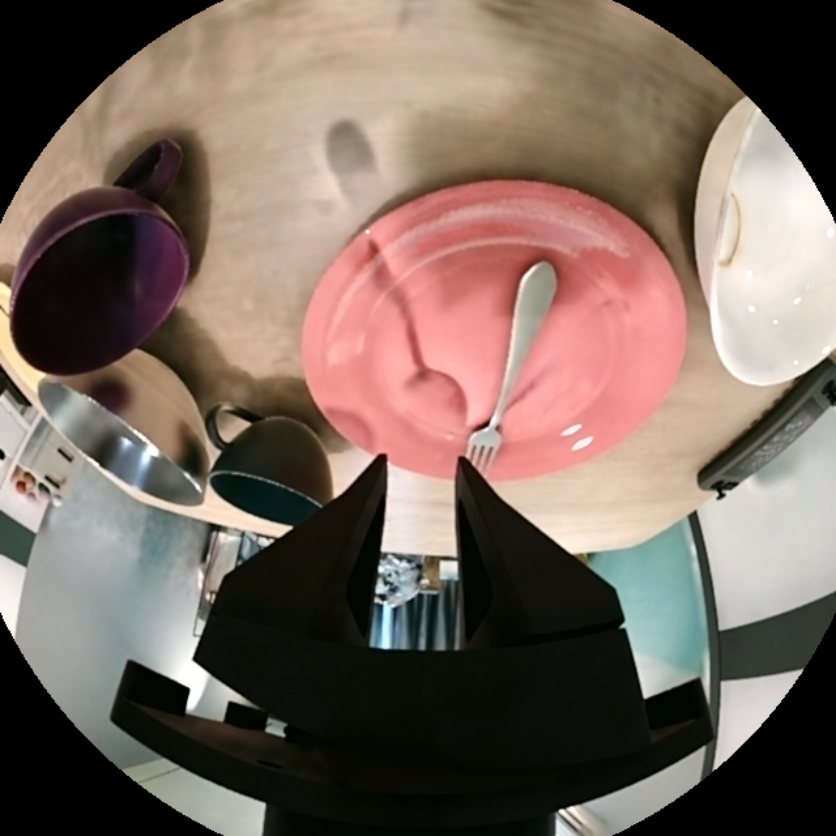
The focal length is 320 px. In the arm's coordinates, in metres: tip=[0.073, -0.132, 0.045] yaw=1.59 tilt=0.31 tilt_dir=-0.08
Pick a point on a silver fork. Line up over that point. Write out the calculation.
Silver fork: pixel (541, 277)
Spot straight below the gripper: (430, 334)
Error right in the image ≈ 0.049 m
Error up in the image ≈ 0.042 m
Image right, in the arm's axes = (cos(yaw), sin(yaw)) = (cos(1.59), sin(1.59)) = (-0.019, 1.000)
Image up, in the arm's axes = (-sin(yaw), cos(yaw)) = (-1.000, -0.019)
Move = error right * image right + error up * image up = 0.049 * (-0.019, 1.000) + 0.042 * (-1.000, -0.019) = (-0.043, 0.048) m
Target = tip + move = (0.073, -0.132) + (-0.043, 0.048) = (0.030, -0.084) m
Length of the move = sqrt((-0.043)^2 + 0.048^2) = 0.064 m
Lined up before the move (within 0.02 m)? 0.064 >= 0.02, so no
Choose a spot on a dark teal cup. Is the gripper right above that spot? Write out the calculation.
Dark teal cup: pixel (284, 474)
Spot straight below the gripper: (430, 334)
Error right in the image ≈ -0.085 m
Error up in the image ≈ -0.062 m
Image right, in the arm's axes = (cos(yaw), sin(yaw)) = (cos(1.59), sin(1.59)) = (-0.019, 1.000)
Image up, in the arm's axes = (-sin(yaw), cos(yaw)) = (-1.000, -0.019)
Move = error right * image right + error up * image up = -0.085 * (-0.019, 1.000) + (-0.062) * (-1.000, -0.019) = (0.064, -0.084) m
Target = tip + move = (0.073, -0.132) + (0.064, -0.084) = (0.137, -0.216) m
Length of the move = sqrt(0.064^2 + (-0.084)^2) = 0.106 m
Lined up (within 0.02 m)? 0.106 >= 0.02, so no
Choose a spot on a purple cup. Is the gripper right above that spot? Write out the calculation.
Purple cup: pixel (114, 290)
Spot straight below the gripper: (430, 334)
Error right in the image ≈ -0.189 m
Error up in the image ≈ 0.056 m
Image right, in the arm's axes = (cos(yaw), sin(yaw)) = (cos(1.59), sin(1.59)) = (-0.019, 1.000)
Image up, in the arm's axes = (-sin(yaw), cos(yaw)) = (-1.000, -0.019)
Move = error right * image right + error up * image up = -0.189 * (-0.019, 1.000) + 0.056 * (-1.000, -0.019) = (-0.052, -0.190) m
Target = tip + move = (0.073, -0.132) + (-0.052, -0.190) = (0.021, -0.322) m
Length of the move = sqrt((-0.052)^2 + (-0.190)^2) = 0.197 m
Lined up (within 0.02 m)? 0.197 >= 0.02, so no
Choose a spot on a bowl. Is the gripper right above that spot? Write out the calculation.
Bowl: pixel (123, 430)
Spot straight below the gripper: (430, 334)
Error right in the image ≈ -0.301 m
Error up in the image ≈ -0.083 m
Image right, in the arm's axes = (cos(yaw), sin(yaw)) = (cos(1.59), sin(1.59)) = (-0.019, 1.000)
Image up, in the arm's axes = (-sin(yaw), cos(yaw)) = (-1.000, -0.019)
Move = error right * image right + error up * image up = -0.301 * (-0.019, 1.000) + (-0.083) * (-1.000, -0.019) = (0.089, -0.299) m
Target = tip + move = (0.073, -0.132) + (0.089, -0.299) = (0.162, -0.431) m
Length of the move = sqrt(0.089^2 + (-0.299)^2) = 0.312 m
Lined up (within 0.02 m)? 0.312 >= 0.02, so no
